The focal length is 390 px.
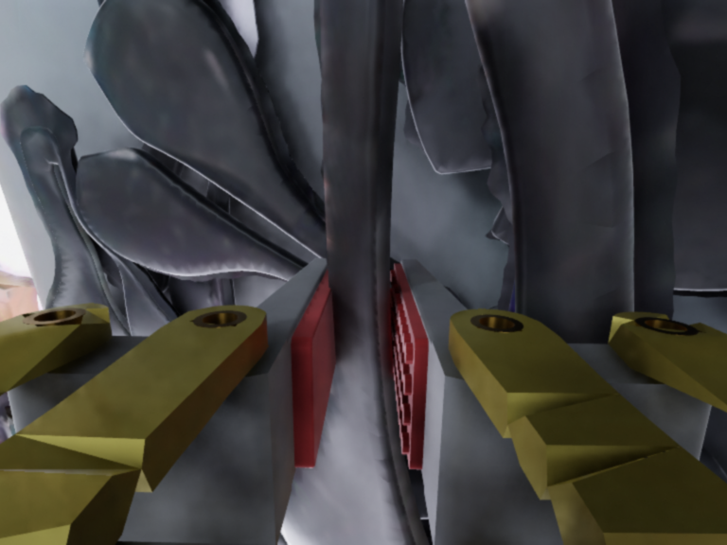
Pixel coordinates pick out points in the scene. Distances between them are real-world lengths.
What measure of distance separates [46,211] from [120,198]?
0.260 ft

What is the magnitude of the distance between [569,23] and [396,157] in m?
0.162

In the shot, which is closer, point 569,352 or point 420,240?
point 569,352

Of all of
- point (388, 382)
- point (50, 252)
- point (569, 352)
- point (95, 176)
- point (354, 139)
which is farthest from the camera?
point (50, 252)

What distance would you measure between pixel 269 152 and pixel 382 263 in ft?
0.480

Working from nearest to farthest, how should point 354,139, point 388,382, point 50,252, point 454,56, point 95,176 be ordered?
point 354,139
point 388,382
point 454,56
point 95,176
point 50,252

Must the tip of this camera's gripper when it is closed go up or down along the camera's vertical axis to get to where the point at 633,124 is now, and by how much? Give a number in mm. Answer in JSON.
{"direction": "up", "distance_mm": 28}

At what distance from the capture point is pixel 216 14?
0.614ft

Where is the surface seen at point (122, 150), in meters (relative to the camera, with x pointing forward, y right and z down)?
(0.221, -0.134, -0.068)

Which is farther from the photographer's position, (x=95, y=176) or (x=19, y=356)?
(x=95, y=176)

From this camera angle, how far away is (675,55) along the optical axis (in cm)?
8.4

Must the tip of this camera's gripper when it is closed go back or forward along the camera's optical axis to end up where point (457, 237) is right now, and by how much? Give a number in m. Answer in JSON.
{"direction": "forward", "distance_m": 0.098}

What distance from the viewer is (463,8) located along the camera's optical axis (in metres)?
0.130

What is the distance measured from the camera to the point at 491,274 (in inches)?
8.21

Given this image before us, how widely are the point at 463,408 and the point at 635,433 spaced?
1.9 cm

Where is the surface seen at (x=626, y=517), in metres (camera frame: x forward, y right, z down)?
(0.019, 0.013, 0.012)

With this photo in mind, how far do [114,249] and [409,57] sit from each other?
220 millimetres

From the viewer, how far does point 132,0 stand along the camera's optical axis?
0.181m

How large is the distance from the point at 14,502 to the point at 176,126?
0.214 meters

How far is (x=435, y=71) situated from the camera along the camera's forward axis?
0.468 feet

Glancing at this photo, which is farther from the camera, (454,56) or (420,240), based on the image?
(420,240)

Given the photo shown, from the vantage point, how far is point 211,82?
0.190 metres

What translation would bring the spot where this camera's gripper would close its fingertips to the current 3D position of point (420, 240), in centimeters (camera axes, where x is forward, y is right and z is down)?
(10.7, 3.1, -2.6)

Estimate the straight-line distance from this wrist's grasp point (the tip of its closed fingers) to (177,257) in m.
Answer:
0.176

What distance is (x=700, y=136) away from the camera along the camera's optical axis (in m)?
0.092

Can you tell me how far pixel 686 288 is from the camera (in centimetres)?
12.0

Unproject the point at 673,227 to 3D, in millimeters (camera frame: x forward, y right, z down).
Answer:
(108, 85, -12)
